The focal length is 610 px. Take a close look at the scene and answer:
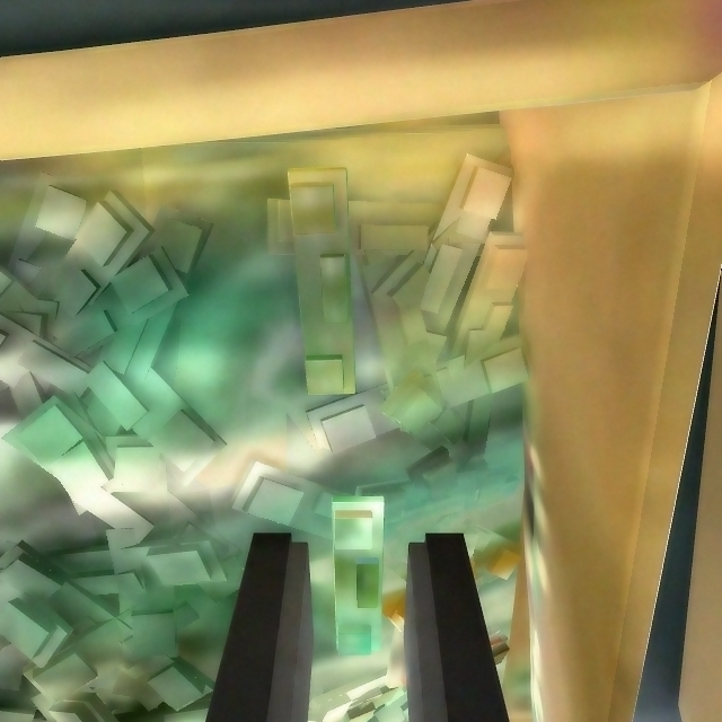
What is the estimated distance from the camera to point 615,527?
0.075 meters

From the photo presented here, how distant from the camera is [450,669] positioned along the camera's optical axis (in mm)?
85

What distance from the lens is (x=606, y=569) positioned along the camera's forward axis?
0.263ft

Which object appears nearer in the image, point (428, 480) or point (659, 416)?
point (659, 416)

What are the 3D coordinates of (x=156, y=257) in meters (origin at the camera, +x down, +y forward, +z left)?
(-0.016, 0.098, 0.033)

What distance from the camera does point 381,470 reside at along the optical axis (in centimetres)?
11.7

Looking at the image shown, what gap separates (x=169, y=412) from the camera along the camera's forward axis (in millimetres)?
101

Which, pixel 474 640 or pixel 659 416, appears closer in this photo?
pixel 659 416

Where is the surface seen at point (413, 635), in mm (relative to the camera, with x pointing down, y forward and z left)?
(43, 97, -8)

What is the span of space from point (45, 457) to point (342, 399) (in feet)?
0.161

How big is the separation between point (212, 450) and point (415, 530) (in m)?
0.044

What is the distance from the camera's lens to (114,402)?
3.90 inches

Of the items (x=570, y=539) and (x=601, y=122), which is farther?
(x=570, y=539)

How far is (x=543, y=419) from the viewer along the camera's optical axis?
11.1 cm

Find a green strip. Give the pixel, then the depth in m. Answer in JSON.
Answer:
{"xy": [360, 621], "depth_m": 0.117}

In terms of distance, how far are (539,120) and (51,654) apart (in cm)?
11.2

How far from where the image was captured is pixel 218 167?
102 millimetres

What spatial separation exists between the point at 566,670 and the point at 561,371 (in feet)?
0.189
